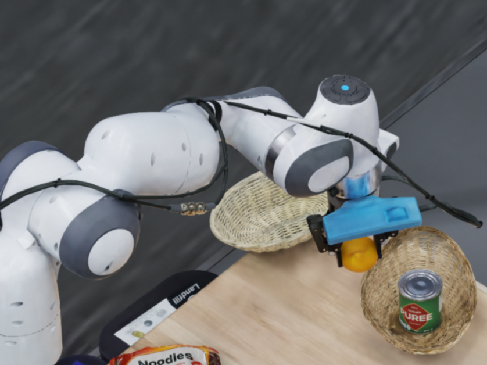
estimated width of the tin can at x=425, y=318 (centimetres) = 7
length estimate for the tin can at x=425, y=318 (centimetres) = 10
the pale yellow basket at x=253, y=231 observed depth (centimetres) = 332
